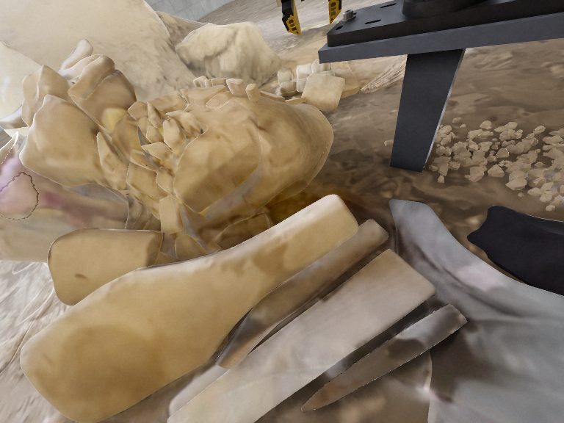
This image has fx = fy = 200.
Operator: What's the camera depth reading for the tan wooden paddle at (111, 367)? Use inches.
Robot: 7.8 inches
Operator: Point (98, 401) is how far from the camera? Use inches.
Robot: 7.9 inches
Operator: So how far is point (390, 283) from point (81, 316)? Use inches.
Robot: 11.4 inches
